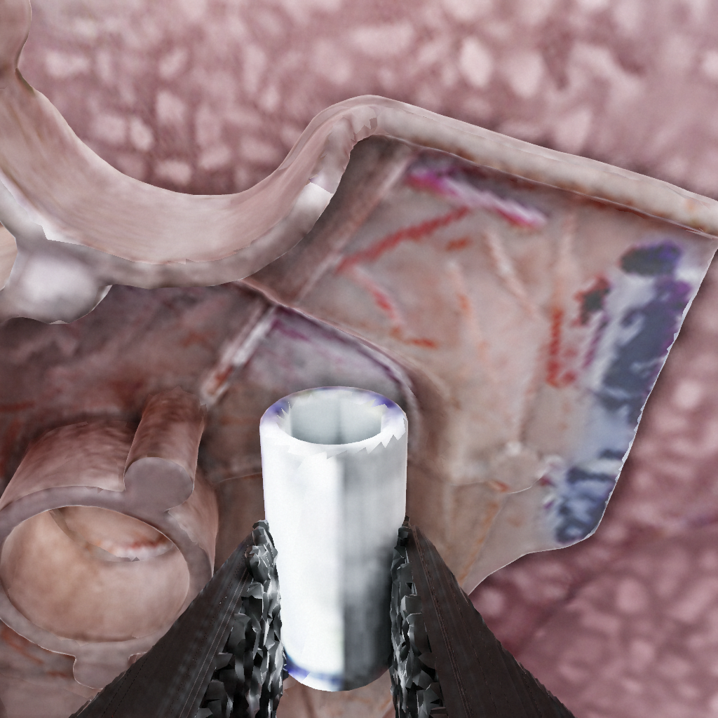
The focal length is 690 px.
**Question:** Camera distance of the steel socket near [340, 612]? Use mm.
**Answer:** 93 mm

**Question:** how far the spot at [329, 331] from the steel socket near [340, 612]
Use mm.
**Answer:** 42 mm

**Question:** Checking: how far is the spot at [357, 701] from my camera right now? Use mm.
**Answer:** 133 mm

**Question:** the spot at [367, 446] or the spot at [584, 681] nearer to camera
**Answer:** The spot at [367, 446]

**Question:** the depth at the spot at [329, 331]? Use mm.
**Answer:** 110 mm

